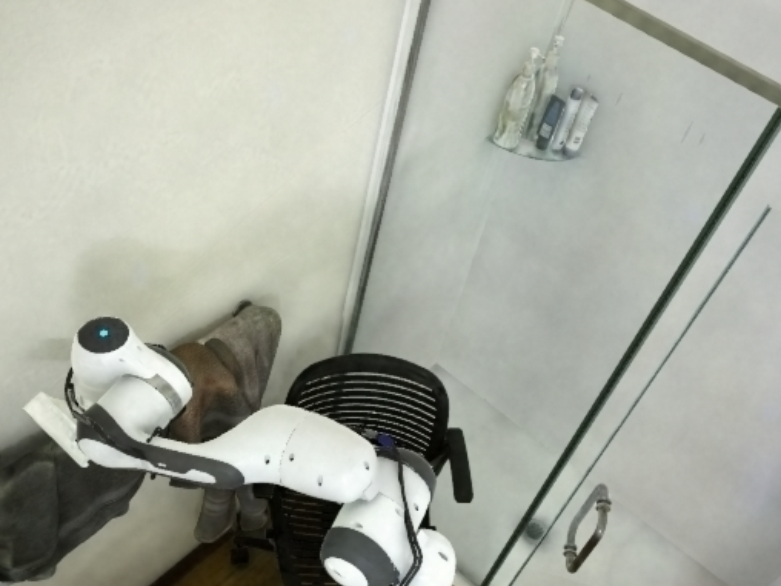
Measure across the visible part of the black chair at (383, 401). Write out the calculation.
True size: about 49.8 cm
Edges: (315, 363), (467, 449)
Apparent size = sqrt((467 - 315)^2 + (449 - 363)^2) = 175 px
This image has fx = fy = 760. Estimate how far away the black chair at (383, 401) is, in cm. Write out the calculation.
Depth = focal length * true size / apparent size = 760 * 49.8 / 175 = 216.3 cm
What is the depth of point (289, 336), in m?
2.046
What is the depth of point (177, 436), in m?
1.611
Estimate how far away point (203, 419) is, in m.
1.694
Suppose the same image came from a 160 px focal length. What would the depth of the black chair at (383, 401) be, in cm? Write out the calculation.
Depth = focal length * true size / apparent size = 160 * 49.8 / 175 = 45.5 cm
